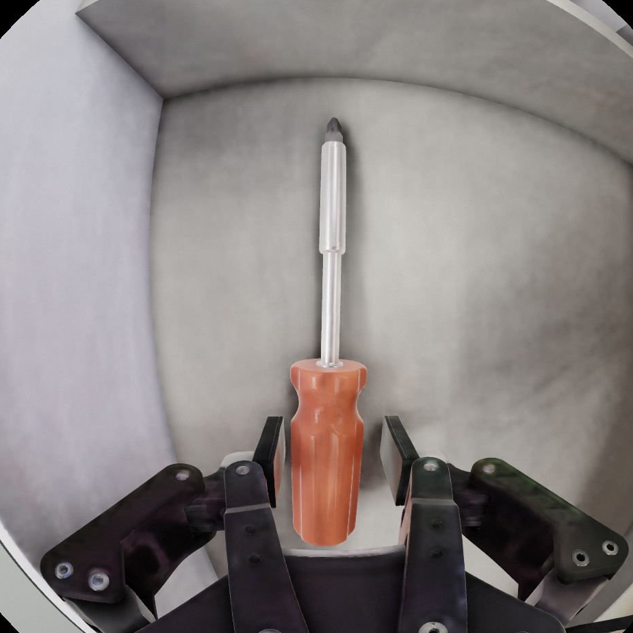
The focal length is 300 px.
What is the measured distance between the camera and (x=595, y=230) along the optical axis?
116 mm

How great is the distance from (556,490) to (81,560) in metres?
0.266

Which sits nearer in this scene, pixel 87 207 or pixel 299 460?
pixel 87 207

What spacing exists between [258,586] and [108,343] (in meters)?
0.097

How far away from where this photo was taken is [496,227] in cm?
11.8

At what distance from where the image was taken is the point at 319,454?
10.2cm

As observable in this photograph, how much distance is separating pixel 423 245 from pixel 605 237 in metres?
0.132

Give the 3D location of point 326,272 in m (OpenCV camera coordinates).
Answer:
(0.004, -0.017, 0.110)

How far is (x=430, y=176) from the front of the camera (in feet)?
0.381

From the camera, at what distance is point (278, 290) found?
0.125m

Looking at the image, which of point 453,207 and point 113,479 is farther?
point 453,207

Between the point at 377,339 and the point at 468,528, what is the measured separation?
0.279 ft

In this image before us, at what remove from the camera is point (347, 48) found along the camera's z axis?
0.087m

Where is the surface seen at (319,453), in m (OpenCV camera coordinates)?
(0.001, 0.051, 0.102)

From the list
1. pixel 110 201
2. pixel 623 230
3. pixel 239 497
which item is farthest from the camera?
pixel 623 230

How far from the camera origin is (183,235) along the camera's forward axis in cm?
12.2

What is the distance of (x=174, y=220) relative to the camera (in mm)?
121
